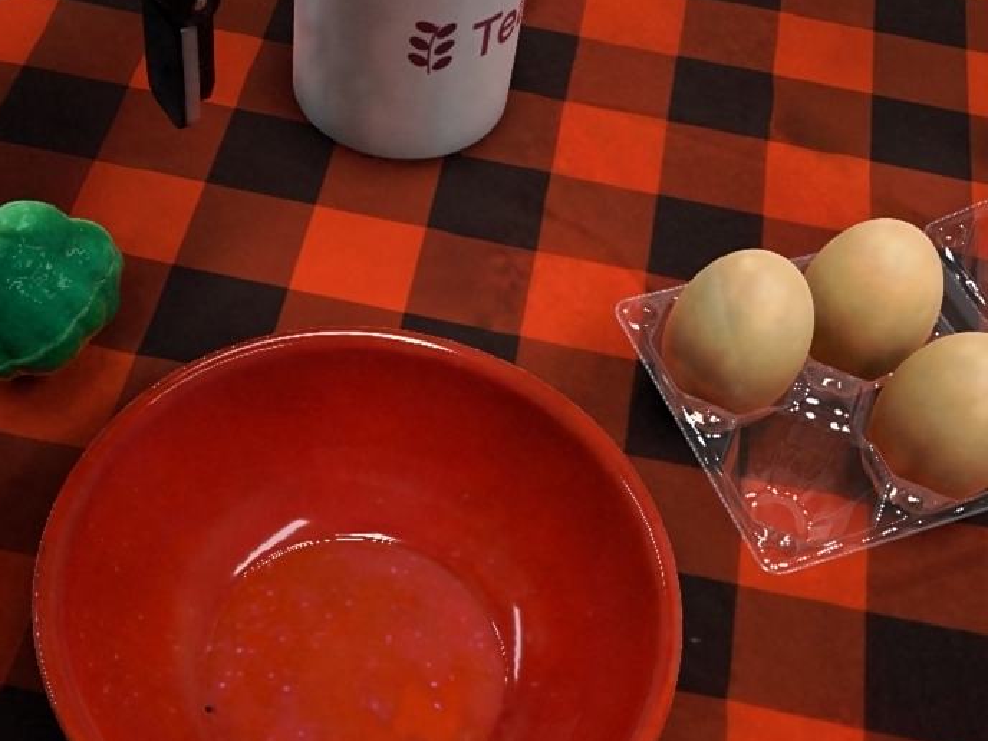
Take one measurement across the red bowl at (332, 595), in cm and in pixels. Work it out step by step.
True span ≈ 16.1 cm
Edge pixels: (33, 615), (682, 615)
Span in the image = 682 - 33 = 649 px
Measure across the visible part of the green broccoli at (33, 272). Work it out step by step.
True span ≈ 5.1 cm
Edge pixels: (33, 201), (33, 374)
Span in the image = 374 - 201 = 173 px
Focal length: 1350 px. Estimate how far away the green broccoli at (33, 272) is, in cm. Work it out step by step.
Depth = focal length * true span / span in the image = 1350 * 5.1 / 173 = 39.8 cm
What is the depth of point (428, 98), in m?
0.48
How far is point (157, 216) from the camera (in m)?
0.47
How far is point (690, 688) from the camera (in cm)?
39.6
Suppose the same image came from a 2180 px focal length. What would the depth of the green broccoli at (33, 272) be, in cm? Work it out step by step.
Depth = focal length * true span / span in the image = 2180 * 5.1 / 173 = 64.3 cm
